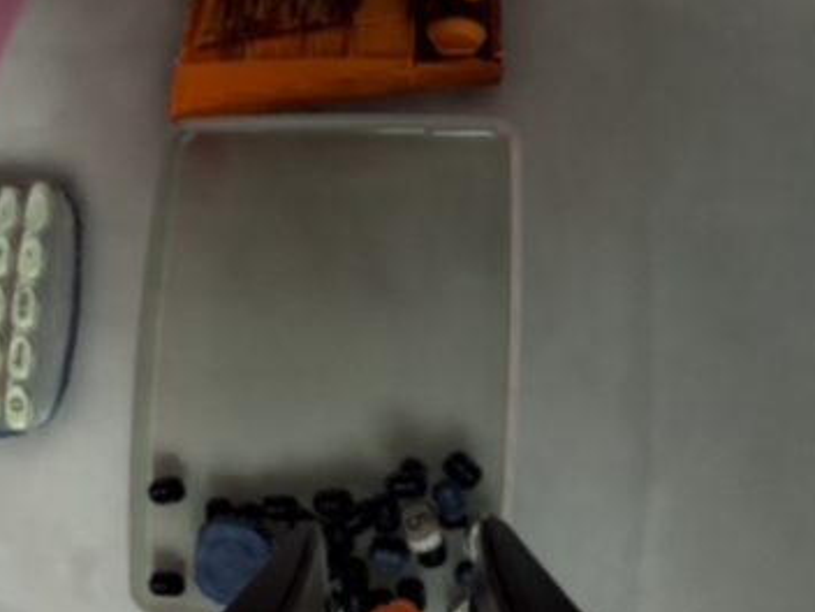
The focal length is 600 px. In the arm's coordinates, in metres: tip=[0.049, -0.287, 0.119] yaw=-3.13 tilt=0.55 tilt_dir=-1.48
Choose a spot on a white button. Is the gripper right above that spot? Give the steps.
White button: pixel (415, 536)
Where the gripper would land: (407, 511)
Gap right in the picture ≈ 0.002 m
Gap up in the picture ≈ -0.005 m
Picture right, in the arm's axes = (cos(yaw), sin(yaw)) = (cos(-3.13), sin(-3.13)) = (-1.000, -0.012)
Picture up, in the arm's axes = (-sin(yaw), cos(yaw)) = (0.012, -1.000)
Move = gap right · picture right + gap up · picture up = 0.002 · (-1.000, -0.012) + (-0.005) · (0.012, -1.000) = (-0.002, 0.005) m
Target = tip + move = (0.049, -0.287) + (-0.002, 0.005) = (0.047, -0.282) m
Distance to move = √((-0.002)² + 0.005²) = 0.005 m
Lined up (within 0.02 m)? 0.005 < 0.02, so yes
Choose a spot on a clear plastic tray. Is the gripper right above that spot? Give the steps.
Clear plastic tray: pixel (297, 365)
Where the gripper would land: (407, 511)
Gap right in the picture ≈ -0.025 m
Gap up in the picture ≈ 0.033 m
Picture right, in the arm's axes = (cos(yaw), sin(yaw)) = (cos(-3.13), sin(-3.13)) = (-1.000, -0.012)
Picture up, in the arm's axes = (-sin(yaw), cos(yaw)) = (0.012, -1.000)
Move = gap right · picture right + gap up · picture up = -0.025 · (-1.000, -0.012) + 0.033 · (0.012, -1.000) = (0.025, -0.033) m
Target = tip + move = (0.049, -0.287) + (0.025, -0.033) = (0.074, -0.320) m
Distance to move = √(0.025² + (-0.033)²) = 0.041 m
Lined up (within 0.02 m)? 0.041 ≥ 0.02, so no
